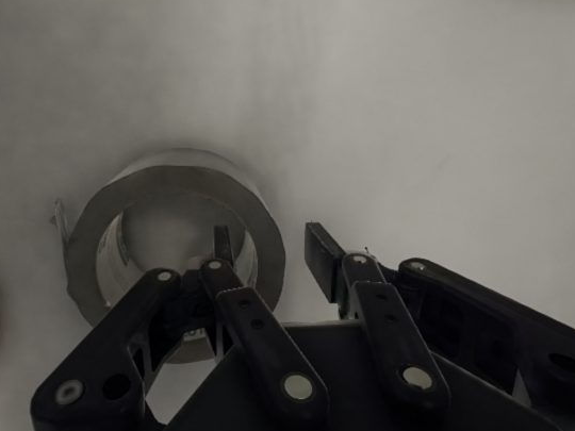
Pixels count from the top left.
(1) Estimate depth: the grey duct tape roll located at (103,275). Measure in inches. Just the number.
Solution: 5.9
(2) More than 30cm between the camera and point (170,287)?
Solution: No
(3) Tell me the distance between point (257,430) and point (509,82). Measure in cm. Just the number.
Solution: 22.6
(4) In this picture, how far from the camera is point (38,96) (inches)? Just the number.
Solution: 5.8
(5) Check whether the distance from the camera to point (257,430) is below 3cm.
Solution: No
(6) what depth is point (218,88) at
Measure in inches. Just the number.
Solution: 6.8
